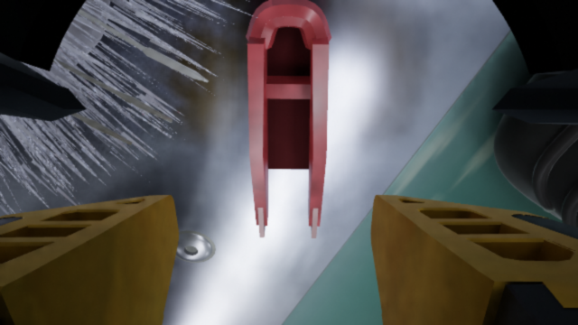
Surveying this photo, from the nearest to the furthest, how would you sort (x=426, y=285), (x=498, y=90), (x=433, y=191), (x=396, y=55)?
(x=426, y=285) < (x=396, y=55) < (x=498, y=90) < (x=433, y=191)

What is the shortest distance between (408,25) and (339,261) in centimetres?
12.1

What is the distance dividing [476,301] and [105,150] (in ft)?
0.36

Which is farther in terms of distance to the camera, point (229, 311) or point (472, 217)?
point (229, 311)

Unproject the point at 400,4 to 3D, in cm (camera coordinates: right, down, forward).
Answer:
(2.7, -3.7, 9.1)

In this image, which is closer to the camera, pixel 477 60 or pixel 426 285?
pixel 426 285

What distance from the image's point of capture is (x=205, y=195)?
0.13 meters

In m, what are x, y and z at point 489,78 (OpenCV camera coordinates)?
(0.067, -0.028, 0.128)

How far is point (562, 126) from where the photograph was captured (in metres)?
0.10

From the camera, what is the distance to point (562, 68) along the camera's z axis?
1.5 centimetres

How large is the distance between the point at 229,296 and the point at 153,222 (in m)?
0.09

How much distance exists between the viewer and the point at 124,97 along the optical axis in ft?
0.27

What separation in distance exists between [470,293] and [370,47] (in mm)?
70

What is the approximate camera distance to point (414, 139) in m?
0.11

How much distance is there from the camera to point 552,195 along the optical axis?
114 millimetres

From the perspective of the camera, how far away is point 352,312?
0.685 ft

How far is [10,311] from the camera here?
0.131 feet
